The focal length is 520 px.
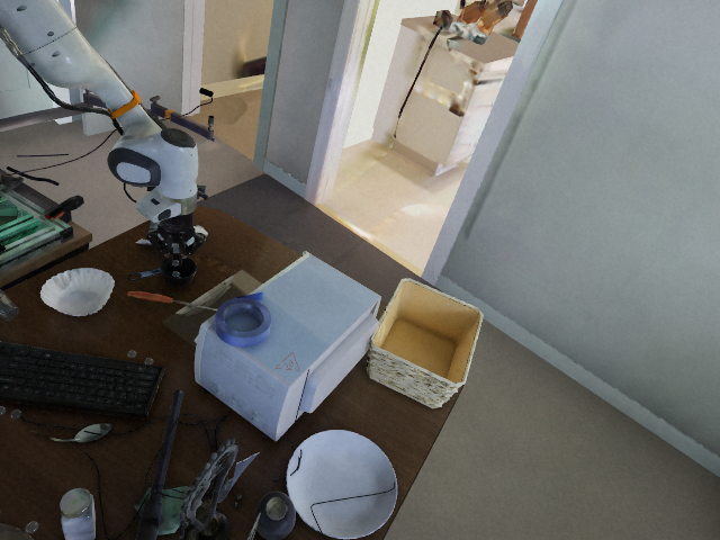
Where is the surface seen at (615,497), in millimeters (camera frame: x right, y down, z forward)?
(1038, 924, 2095)

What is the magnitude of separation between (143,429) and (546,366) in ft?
6.815

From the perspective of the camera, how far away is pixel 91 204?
2675 mm

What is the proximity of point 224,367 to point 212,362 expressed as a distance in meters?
0.033

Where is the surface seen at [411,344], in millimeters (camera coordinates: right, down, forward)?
(137, 200, 1381)

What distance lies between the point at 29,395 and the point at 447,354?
3.130ft

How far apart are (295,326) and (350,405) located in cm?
26.1

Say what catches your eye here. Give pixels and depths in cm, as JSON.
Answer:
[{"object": "white coffee filter", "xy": [61, 291], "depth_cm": 122.0}, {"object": "black keyboard", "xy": [109, 385], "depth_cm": 105.8}, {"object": "woven basket", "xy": [410, 339], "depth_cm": 139.7}, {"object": "white microwave oven", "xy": [306, 309], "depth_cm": 110.3}, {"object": "dark metal statue", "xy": [206, 527], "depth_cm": 88.1}, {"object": "long dark pole", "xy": [176, 401], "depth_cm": 102.7}]

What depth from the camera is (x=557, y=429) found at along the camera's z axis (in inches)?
90.30

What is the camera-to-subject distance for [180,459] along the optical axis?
99.8 centimetres

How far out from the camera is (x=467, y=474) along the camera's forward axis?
6.595 feet

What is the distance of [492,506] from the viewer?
1.931m

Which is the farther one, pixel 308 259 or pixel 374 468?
pixel 308 259

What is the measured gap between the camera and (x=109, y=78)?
1045 mm

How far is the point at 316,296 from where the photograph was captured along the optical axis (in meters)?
1.143

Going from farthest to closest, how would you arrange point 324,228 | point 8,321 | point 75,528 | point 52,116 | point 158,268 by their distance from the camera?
point 324,228 → point 52,116 → point 158,268 → point 8,321 → point 75,528

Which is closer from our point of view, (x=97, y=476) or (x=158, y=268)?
(x=97, y=476)

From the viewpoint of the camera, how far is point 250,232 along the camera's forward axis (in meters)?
1.592
